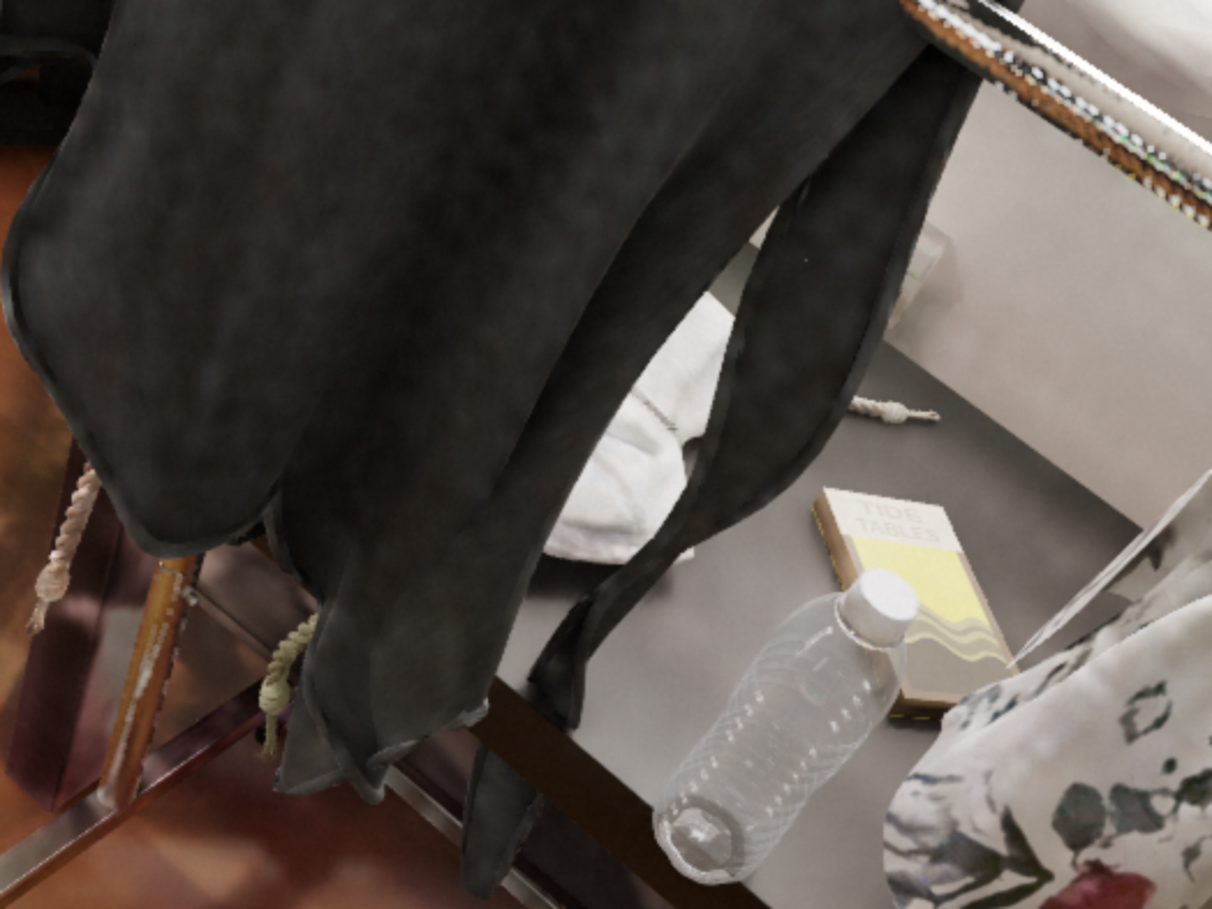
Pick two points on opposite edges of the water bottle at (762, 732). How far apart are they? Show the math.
True span ~ 5.6 cm
Edges: (726, 705), (825, 781)
Span in pixels = sqrt((825 - 726)**2 + (781 - 705)**2) = 125 px
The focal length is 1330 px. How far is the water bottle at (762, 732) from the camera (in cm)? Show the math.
Depth = focal length * true span / span in pixels = 1330 * 5.6 / 125 = 59.6 cm
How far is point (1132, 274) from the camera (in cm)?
137.5
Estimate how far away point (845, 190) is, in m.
0.467
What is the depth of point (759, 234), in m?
1.561
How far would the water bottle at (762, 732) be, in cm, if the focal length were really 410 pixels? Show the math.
Depth = focal length * true span / span in pixels = 410 * 5.6 / 125 = 18.4 cm
